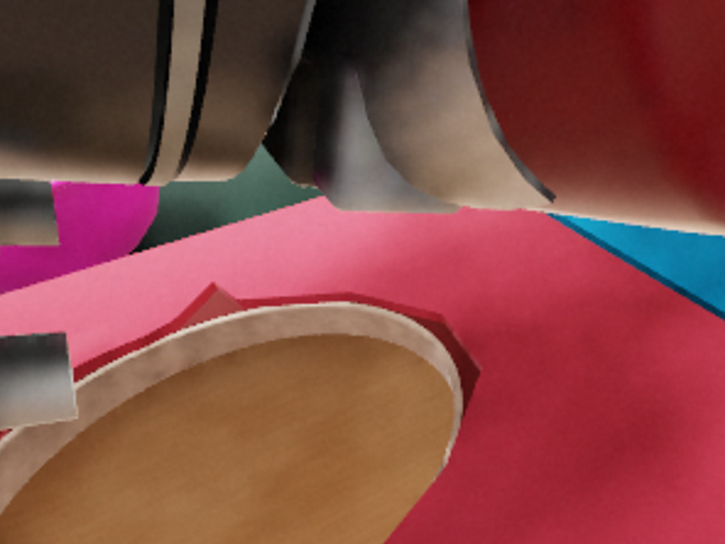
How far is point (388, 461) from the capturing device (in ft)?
0.578

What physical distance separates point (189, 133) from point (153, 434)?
11.9 centimetres

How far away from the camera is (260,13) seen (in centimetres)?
3.6

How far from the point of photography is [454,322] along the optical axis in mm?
90

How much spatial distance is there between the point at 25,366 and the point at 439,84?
1.78 inches

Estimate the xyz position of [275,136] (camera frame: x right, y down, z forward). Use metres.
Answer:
(-0.004, -0.009, 0.046)

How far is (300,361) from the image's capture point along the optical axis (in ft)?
0.504

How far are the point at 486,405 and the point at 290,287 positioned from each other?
5.0 centimetres

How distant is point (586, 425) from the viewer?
2.52 inches

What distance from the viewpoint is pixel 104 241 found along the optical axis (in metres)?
0.495

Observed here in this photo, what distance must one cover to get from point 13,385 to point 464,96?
47mm

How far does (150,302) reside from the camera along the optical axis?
121 millimetres

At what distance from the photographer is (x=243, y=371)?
0.493ft

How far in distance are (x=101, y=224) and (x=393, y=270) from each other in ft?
1.340

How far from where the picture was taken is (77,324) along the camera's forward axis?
0.120 metres

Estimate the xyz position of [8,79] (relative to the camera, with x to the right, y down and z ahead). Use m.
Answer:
(-0.015, -0.009, 0.038)

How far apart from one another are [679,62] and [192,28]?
0.95 inches

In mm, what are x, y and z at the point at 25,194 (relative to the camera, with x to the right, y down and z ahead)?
(-34, -8, 87)
